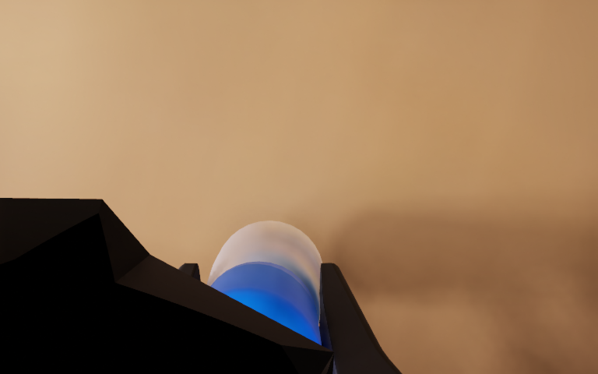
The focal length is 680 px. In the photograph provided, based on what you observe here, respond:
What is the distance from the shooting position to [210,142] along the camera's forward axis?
0.198m

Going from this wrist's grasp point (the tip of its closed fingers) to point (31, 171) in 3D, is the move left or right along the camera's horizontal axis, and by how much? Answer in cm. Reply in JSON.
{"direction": "left", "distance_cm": 7.0}

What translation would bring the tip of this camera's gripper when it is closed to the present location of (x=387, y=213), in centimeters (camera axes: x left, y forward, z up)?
(-3.4, 6.3, 1.2)

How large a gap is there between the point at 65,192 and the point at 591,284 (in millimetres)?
159

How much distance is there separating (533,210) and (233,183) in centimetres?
8.9

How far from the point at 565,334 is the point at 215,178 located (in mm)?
115

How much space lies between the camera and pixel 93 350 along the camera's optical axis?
23 mm

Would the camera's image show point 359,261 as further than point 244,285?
Yes

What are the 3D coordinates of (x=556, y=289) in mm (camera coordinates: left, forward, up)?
(-77, 203, -31)

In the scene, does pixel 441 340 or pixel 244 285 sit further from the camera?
pixel 441 340

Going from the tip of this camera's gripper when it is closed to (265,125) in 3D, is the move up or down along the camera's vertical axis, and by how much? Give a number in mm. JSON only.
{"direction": "up", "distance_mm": 38}

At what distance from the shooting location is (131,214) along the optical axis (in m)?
0.200

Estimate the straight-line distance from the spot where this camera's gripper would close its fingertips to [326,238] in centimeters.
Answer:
6.5

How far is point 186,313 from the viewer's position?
0.071 ft

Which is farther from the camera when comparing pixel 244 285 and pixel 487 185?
pixel 487 185

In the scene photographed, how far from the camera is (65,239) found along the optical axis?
0.066 feet

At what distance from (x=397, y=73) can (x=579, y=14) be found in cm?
5.5

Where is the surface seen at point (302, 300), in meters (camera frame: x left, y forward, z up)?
(-0.001, 0.112, -0.019)

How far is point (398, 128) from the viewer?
198 mm

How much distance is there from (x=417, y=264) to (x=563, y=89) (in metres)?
0.066

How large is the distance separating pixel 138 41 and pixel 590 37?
13.0 centimetres

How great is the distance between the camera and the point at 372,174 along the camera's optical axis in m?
0.199

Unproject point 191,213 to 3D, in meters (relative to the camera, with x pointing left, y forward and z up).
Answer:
(0.032, 0.200, -0.008)

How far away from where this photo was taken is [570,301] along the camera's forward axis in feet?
0.668

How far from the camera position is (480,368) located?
205 millimetres
